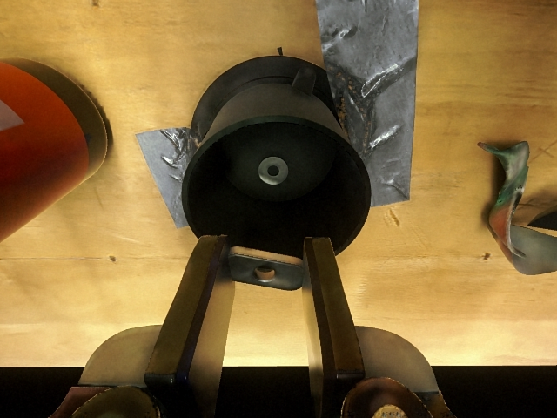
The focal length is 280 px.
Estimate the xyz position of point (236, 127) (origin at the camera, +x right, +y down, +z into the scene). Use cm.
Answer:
(-1.5, -2.9, 10.2)

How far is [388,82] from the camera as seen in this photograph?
6.14 inches

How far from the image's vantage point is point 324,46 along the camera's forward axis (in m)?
0.15

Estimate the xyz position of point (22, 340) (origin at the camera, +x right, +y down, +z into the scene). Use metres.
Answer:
(-0.253, 0.130, 0.280)

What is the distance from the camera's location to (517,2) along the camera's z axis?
138mm

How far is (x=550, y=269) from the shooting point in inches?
6.32

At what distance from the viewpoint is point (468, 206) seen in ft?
0.65

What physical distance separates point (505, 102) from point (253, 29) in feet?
0.48

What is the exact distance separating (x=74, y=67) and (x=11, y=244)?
0.503 ft

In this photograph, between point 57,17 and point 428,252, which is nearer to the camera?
point 57,17

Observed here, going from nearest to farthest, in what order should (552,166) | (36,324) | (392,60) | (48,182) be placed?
(48,182)
(392,60)
(552,166)
(36,324)

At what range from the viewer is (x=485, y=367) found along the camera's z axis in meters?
0.57

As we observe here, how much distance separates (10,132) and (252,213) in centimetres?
11.4

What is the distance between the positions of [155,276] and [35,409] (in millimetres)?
524

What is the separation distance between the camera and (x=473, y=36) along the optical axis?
0.14 m

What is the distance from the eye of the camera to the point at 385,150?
6.95 inches

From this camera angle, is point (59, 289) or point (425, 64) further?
point (59, 289)
